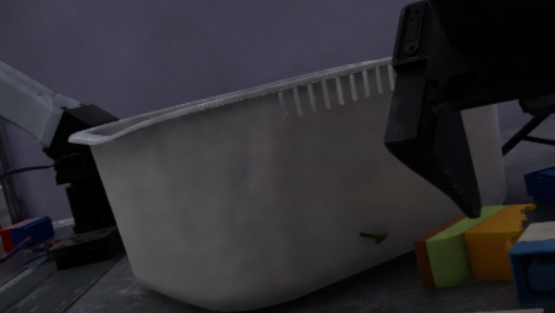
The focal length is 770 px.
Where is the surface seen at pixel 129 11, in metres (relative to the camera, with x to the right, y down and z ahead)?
(-0.240, -0.234, 1.233)

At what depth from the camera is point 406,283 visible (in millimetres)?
522

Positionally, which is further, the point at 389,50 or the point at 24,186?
the point at 24,186

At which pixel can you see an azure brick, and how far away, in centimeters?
[542,276], 42.2 centimeters

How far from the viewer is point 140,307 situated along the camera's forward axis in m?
0.624

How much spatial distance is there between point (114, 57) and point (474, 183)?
2.992ft

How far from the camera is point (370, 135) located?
0.545m

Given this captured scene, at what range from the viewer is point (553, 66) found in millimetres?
347

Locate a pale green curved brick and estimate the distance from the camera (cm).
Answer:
(444, 254), 49.1 cm

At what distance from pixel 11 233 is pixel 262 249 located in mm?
673

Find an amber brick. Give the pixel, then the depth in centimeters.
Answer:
[488,265], 48.6 centimeters

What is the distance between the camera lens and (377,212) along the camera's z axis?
55.4cm

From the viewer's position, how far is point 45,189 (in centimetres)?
128.7

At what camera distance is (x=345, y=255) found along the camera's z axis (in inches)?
21.30

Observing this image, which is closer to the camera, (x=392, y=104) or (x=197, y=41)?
(x=392, y=104)

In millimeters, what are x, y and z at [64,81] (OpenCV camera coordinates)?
(-351, -124, 1259)

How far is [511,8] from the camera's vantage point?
342 millimetres

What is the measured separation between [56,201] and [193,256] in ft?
2.688

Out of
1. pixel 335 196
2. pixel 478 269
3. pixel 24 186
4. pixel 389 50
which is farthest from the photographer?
pixel 24 186

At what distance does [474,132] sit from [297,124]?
169mm
